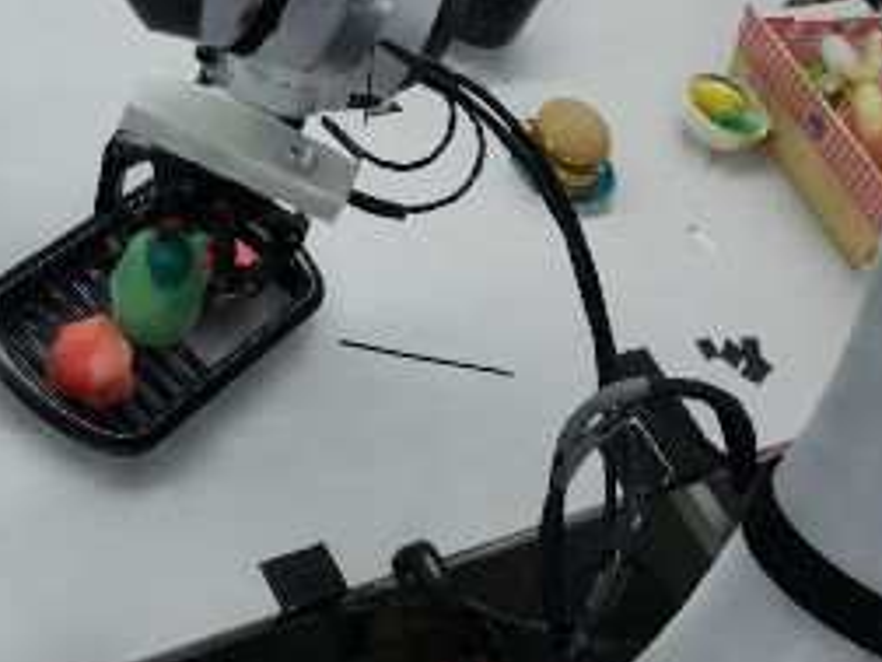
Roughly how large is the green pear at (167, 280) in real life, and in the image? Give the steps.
Actual size ≈ 6.0 cm
Opposite edges: (112, 302), (199, 269)
Size in pixels = √((199 − 112)² + (302 − 269)²) = 93 px
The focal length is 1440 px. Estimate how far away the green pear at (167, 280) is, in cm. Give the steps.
Distance = focal length × actual size / size in pixels = 1440 × 6.0 / 93 = 92.9 cm
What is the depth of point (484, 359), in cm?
106.6
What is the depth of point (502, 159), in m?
1.23
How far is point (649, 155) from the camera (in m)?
1.30
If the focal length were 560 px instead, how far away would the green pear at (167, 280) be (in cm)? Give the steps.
Distance = focal length × actual size / size in pixels = 560 × 6.0 / 93 = 36.1 cm
